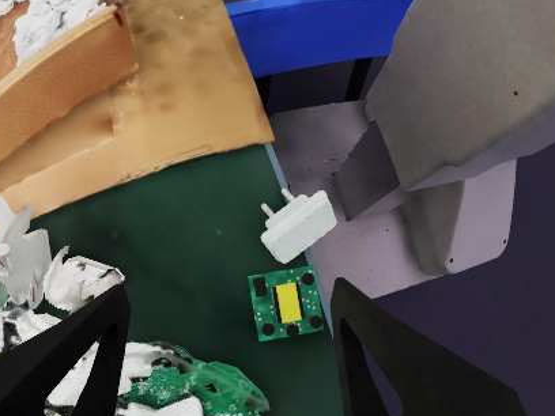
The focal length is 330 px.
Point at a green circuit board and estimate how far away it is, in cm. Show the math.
Pixel: (286, 301)
Edge pixels: (280, 270), (291, 337)
Size in the image = √((291 - 280)² + (337 - 270)²) = 68 px
Physical size ≈ 4.6 cm
Distance from the camera = focal length × physical size / size in the image = 330 × 4.6 / 68 = 22.3 cm
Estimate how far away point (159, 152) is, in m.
0.23
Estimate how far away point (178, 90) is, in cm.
24.0
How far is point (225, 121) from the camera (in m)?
0.24
